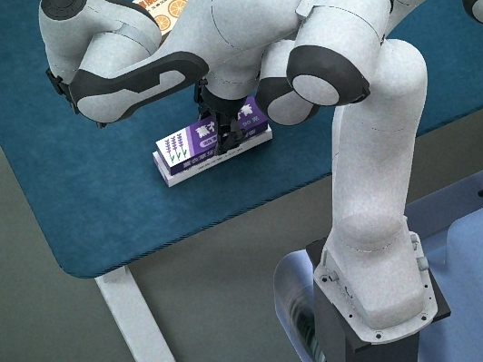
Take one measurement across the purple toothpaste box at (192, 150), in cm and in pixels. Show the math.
Real size ≈ 6.3 cm
Endpoints: (182, 129), (199, 163)
Size in the image = √((199 - 182)² + (163 - 129)²) = 38 px
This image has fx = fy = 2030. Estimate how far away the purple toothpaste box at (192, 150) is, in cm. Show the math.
Depth = focal length × real size / size in the image = 2030 × 6.3 / 38 = 336.6 cm
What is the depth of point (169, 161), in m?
3.376
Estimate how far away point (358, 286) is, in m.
3.231
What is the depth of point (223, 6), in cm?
277.2
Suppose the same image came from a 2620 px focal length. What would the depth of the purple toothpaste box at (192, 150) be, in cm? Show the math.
Depth = focal length × real size / size in the image = 2620 × 6.3 / 38 = 434.4 cm
